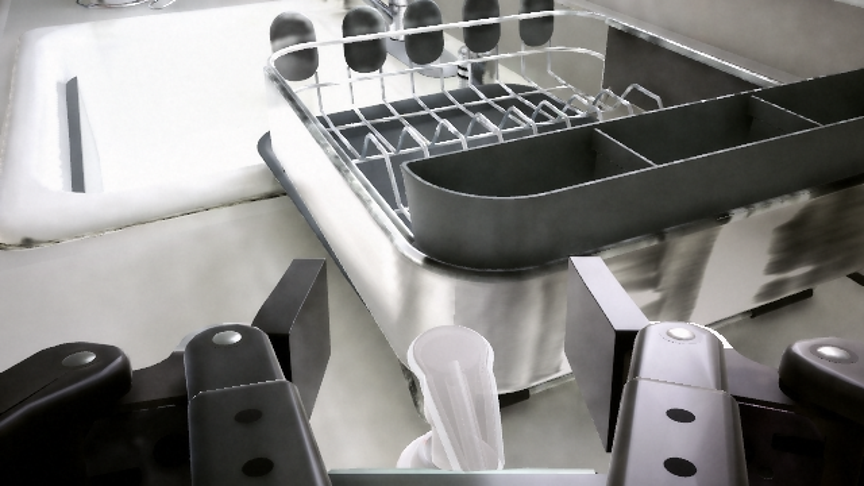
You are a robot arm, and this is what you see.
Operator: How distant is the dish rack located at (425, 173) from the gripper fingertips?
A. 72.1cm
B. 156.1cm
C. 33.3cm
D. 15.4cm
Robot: D.
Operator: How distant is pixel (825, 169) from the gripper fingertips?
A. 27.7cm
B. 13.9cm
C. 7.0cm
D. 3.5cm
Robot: A.
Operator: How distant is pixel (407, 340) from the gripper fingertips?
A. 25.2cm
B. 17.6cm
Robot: B.
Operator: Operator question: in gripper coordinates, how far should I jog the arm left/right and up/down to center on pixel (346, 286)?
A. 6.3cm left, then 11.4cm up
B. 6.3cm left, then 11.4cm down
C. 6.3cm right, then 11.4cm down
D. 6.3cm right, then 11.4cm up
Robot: B.
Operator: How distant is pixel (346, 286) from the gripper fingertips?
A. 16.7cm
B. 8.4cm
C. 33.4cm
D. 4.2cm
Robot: C.
